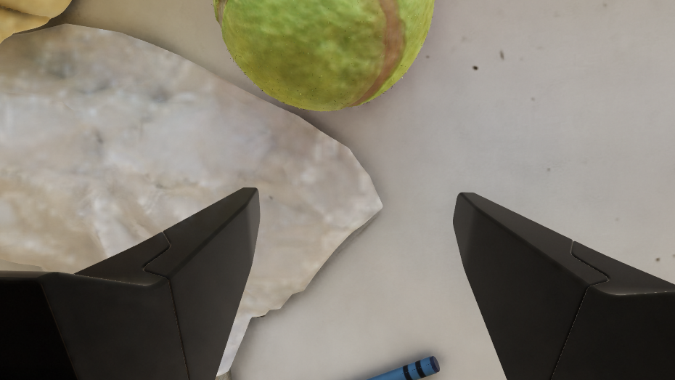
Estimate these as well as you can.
Query: I'd like the distance from the camera to point (636, 133).
Options: 15.5cm | 1.6cm | 3.5cm | 7.4cm
Result: 15.5cm
Query: Tell me the distance between the camera and the blue crayon at (392, 378).
Options: 11.1cm | 19.8cm
Result: 19.8cm
Query: Which one is closer up, point (320, 171) or point (547, 279)?
Options: point (547, 279) | point (320, 171)
Result: point (547, 279)
Query: How far into the scene is point (162, 123), counting from the camera?
Options: 26.9cm | 18.2cm
Result: 18.2cm
